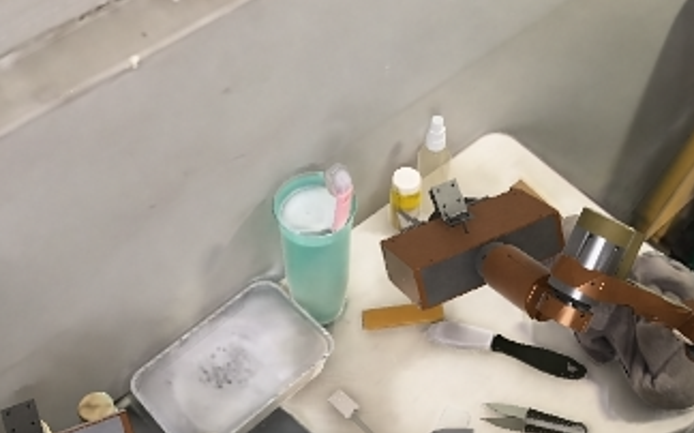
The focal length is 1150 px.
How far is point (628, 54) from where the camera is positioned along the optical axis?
1568 millimetres

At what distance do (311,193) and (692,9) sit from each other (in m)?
0.793

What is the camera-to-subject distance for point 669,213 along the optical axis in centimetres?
219.9

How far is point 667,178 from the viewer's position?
161.4cm

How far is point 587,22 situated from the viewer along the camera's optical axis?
1.412 meters

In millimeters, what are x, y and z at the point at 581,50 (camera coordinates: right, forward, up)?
(300, 1450, 213)

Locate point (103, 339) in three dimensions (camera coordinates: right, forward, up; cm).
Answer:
(-21.8, 110.9, -11.1)

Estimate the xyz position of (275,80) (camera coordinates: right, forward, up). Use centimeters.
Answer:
(-6.2, 103.9, 12.1)

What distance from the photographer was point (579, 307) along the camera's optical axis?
0.936 metres

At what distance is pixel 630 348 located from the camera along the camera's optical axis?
1151 millimetres

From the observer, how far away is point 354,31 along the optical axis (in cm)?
107.5

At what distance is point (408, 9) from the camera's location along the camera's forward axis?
111.4cm

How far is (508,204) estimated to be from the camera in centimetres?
112.6
